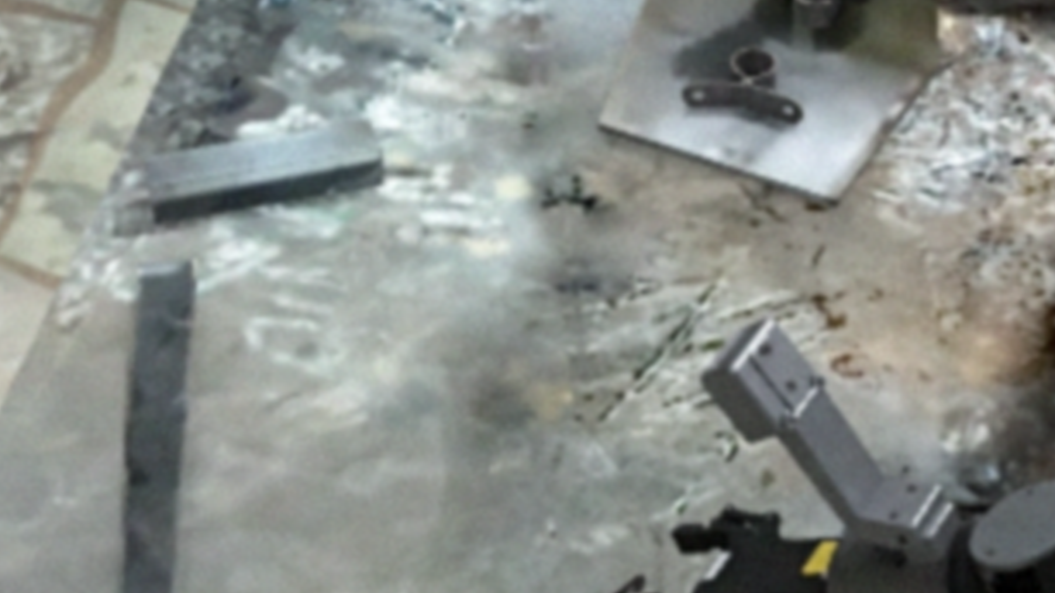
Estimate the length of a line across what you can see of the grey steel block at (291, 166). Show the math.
True size ≈ 17.4 cm
Endpoints: (148, 190), (382, 151)
Size in pixels = √((382 - 148)² + (190 - 151)²) = 237 px
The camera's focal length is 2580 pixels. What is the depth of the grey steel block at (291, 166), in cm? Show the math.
Depth = focal length · true size / size in pixels = 2580 · 17.4 / 237 = 189.4 cm
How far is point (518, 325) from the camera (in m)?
1.859
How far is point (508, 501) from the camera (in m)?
1.730
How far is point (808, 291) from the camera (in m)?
1.895
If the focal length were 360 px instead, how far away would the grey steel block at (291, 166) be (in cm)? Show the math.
Depth = focal length · true size / size in pixels = 360 · 17.4 / 237 = 26.4 cm
